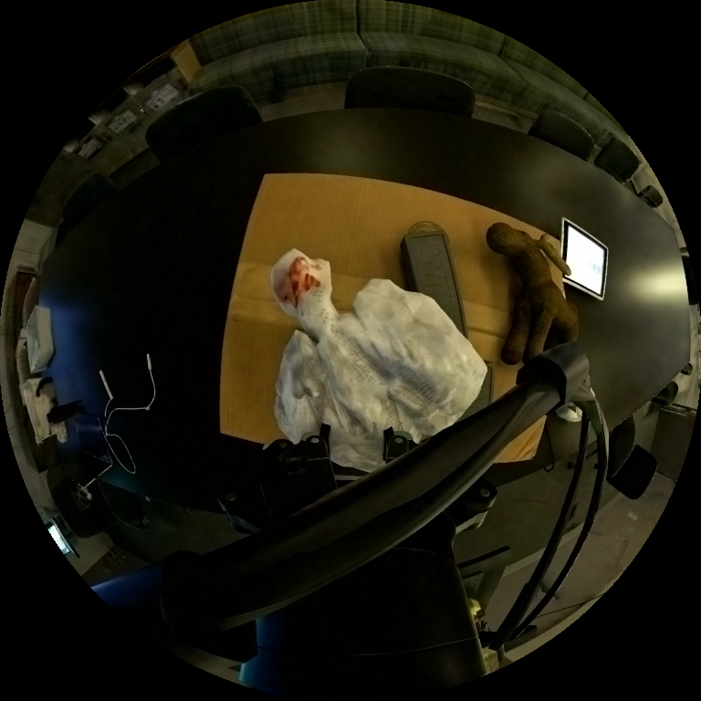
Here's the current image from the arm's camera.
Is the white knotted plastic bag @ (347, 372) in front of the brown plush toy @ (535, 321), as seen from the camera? Yes
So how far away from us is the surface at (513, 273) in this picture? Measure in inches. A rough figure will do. 10 inches.
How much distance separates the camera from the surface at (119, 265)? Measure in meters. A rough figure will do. 0.52 meters or so.
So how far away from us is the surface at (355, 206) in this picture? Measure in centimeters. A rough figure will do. 26 centimeters.
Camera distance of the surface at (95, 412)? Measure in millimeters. 548 millimeters.
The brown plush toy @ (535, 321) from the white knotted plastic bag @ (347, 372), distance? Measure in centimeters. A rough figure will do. The distance is about 24 centimeters.
